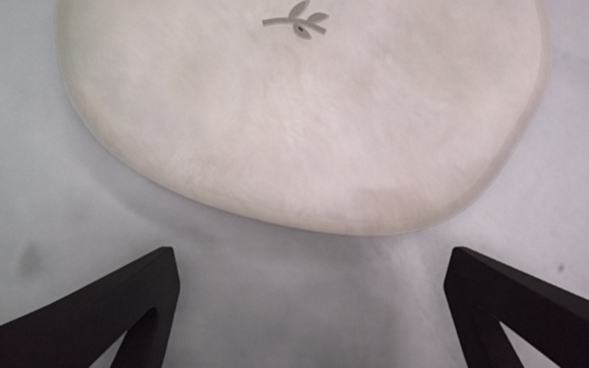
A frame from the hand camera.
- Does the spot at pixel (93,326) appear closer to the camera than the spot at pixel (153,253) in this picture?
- yes
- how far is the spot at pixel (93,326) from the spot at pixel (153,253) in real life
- 2.6 centimetres
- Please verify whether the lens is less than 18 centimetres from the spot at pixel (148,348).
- yes
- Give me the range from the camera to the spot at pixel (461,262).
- 8.1 centimetres
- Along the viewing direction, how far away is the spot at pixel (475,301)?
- 7.5 centimetres
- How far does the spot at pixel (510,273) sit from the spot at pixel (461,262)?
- 1.6 centimetres
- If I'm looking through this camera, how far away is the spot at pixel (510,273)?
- 6.6 centimetres
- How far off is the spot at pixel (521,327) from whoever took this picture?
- 6.1 centimetres
